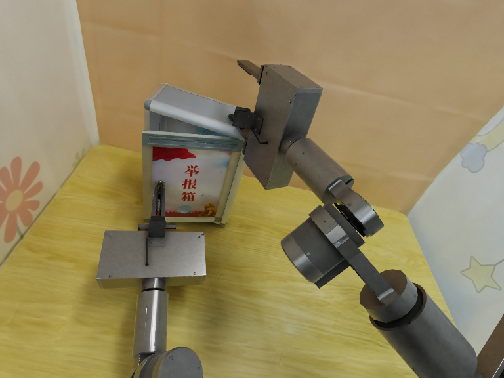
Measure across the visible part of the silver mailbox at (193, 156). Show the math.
Real size ≈ 29.0 cm
Endpoints: (191, 221), (196, 93)
Apparent size = sqrt((196 - 191)^2 + (221 - 93)^2) = 128 px
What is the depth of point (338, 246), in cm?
29.8
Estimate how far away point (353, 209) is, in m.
0.30
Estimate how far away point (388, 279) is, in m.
0.34
